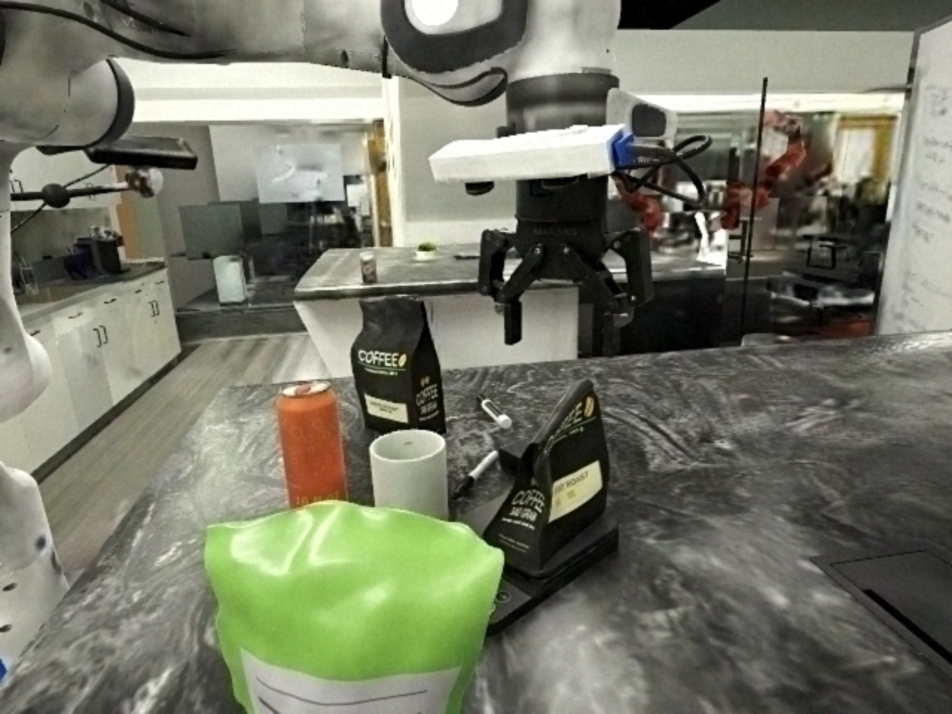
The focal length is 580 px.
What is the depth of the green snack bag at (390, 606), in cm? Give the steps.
True size ≈ 14.5 cm
Endpoints: (219, 606), (492, 606)
Apparent size = 492 − 219 = 273 px
Depth = focal length × true size / apparent size = 580 × 14.5 / 273 = 30.8 cm
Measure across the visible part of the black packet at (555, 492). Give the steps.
True size ≈ 16.0 cm
Endpoints: (508, 560), (603, 425)
Apparent size = √((603 − 508)² + (560 − 425)²) = 165 px
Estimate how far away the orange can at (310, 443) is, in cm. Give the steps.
True size ≈ 6.4 cm
Endpoints: (281, 447), (341, 440)
Apparent size = √((341 − 281)² + (447 − 440)²) = 60 px
Depth = focal length × true size / apparent size = 580 × 6.4 / 60 = 61.9 cm
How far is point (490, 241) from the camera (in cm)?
50.6
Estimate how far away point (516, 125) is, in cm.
43.9
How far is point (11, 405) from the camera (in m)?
0.625
